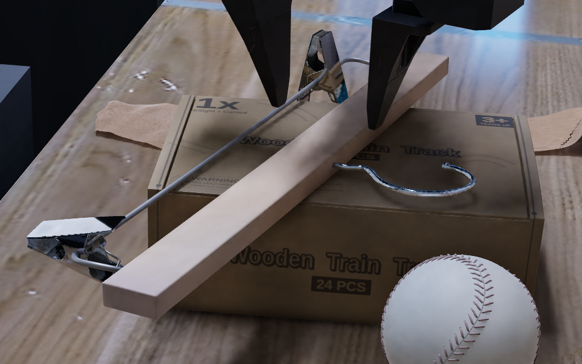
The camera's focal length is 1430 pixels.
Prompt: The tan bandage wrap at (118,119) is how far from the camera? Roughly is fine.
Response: about 0.98 meters

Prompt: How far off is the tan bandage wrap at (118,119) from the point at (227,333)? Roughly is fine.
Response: about 0.28 meters

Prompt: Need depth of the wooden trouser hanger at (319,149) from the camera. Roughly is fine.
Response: about 0.75 meters

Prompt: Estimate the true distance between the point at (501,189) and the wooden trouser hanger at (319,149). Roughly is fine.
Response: about 0.10 meters

